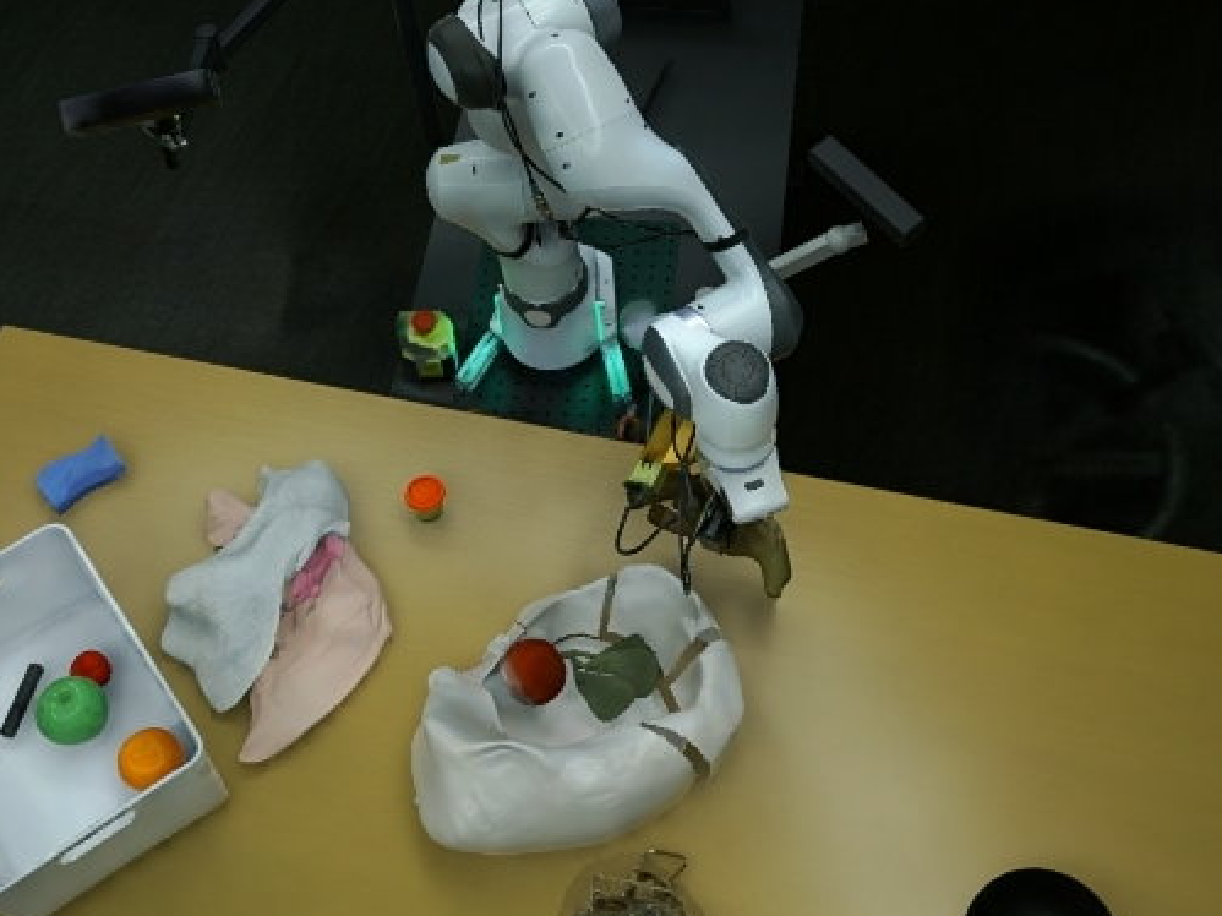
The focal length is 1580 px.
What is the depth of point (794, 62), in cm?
269.8
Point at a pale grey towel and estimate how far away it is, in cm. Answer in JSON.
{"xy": [241, 576], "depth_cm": 192.4}
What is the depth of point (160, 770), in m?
1.832
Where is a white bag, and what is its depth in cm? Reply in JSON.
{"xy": [493, 797], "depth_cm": 174.2}
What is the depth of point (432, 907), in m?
1.793
